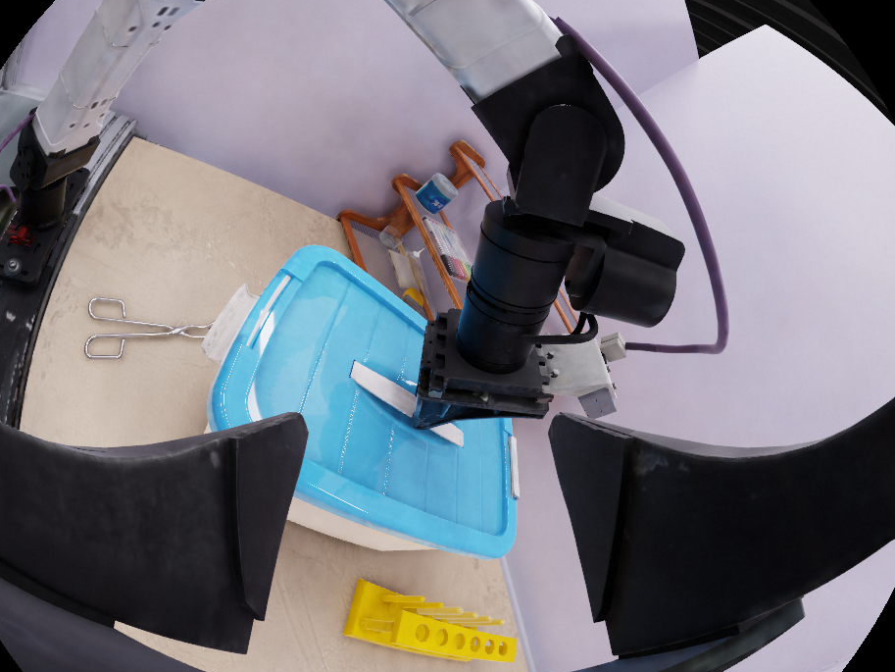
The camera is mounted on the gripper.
Q: How far do the arm's fingertips sit from the surface at <463, 453>? Reply in plain English.
A: Approximately 26.0 cm.
Q: would 6.9 cm of forward travel leave the gripper short of the surface at <487, 260>
True or false?
A: true
Q: Quick one: depth of the surface at <86, 317>? Reply in plain English.
A: 25.8 cm, roughly.
Q: How far does the surface at <487, 260> sit to either side of the jaws? Reply in plain English.
A: Probably 3.2 cm right.
Q: Can you see if the surface at <86, 317> is left of the fingertips? True or false?
A: true
